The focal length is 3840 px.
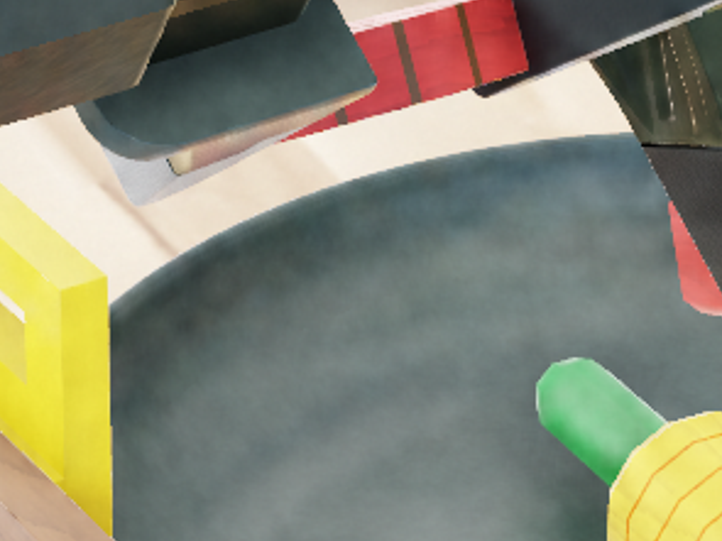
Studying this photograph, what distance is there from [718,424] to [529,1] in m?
0.181

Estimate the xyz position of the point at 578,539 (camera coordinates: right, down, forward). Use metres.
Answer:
(0.037, 0.045, 0.646)

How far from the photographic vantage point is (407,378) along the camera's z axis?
681mm

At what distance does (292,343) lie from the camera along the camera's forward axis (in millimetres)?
676

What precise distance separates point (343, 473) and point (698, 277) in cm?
7.4

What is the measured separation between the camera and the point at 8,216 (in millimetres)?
485

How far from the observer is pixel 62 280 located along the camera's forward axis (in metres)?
0.472

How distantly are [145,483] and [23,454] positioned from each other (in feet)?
0.512

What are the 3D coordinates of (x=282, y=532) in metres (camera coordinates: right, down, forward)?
(-0.013, 0.044, 0.645)

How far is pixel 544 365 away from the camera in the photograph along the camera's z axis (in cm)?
68.8

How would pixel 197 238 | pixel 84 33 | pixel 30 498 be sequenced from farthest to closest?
pixel 197 238
pixel 30 498
pixel 84 33

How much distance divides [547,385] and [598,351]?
40 mm

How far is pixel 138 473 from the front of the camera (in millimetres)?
643

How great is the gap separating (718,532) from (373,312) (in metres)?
0.106

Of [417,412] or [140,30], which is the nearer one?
[140,30]

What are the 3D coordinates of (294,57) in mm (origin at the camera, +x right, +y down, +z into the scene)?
(-7, -21, 378)

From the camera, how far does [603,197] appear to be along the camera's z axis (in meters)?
0.702

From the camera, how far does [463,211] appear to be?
695mm

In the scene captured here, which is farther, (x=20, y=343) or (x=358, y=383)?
(x=358, y=383)

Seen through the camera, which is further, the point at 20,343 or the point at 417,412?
the point at 417,412

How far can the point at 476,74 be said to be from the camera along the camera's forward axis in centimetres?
44.7

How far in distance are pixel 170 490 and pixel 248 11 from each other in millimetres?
280

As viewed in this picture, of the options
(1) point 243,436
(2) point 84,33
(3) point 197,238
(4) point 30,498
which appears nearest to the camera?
(2) point 84,33
